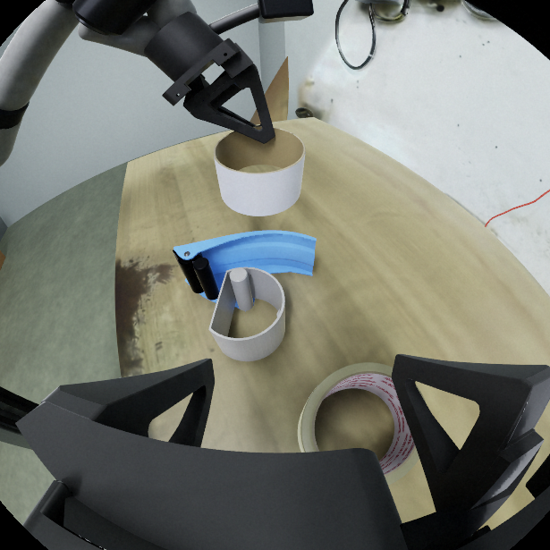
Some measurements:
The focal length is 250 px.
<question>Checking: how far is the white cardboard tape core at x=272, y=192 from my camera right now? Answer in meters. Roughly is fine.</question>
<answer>Approximately 0.19 meters.</answer>
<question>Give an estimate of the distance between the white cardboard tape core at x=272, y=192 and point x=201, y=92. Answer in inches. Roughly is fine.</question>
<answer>Approximately 4 inches.</answer>
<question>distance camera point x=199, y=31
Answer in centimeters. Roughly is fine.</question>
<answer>Approximately 12 centimeters.</answer>
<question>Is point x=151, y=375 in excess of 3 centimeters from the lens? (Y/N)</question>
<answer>Y.</answer>
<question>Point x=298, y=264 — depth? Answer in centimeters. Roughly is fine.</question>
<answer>Approximately 28 centimeters.</answer>
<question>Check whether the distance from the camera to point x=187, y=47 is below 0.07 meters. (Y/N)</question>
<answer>N.</answer>
